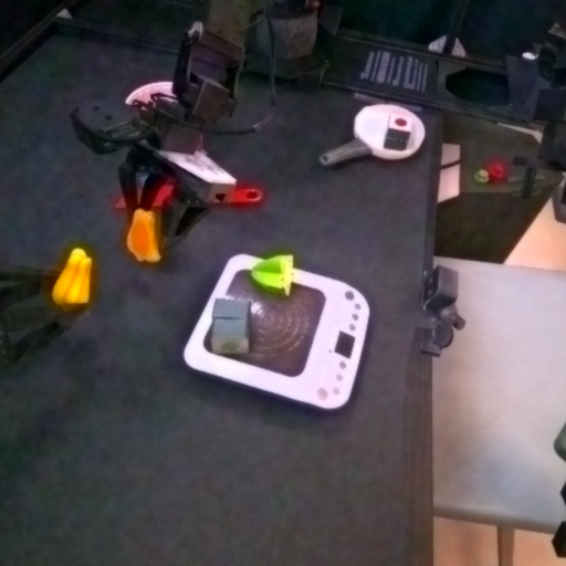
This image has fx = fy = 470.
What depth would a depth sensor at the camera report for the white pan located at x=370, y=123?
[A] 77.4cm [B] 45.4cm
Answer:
A
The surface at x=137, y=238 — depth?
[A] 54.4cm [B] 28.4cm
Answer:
A
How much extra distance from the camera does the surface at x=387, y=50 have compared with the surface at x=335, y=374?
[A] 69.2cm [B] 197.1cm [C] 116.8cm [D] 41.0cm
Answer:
D
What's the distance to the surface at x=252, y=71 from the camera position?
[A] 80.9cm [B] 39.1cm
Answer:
A
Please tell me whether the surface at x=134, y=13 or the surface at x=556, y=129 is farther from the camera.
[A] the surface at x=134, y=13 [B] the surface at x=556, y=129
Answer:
A
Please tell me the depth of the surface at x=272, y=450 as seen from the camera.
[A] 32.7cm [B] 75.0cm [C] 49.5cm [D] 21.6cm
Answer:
C
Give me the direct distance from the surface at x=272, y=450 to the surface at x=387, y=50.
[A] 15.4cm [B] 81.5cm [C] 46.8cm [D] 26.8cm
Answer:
B
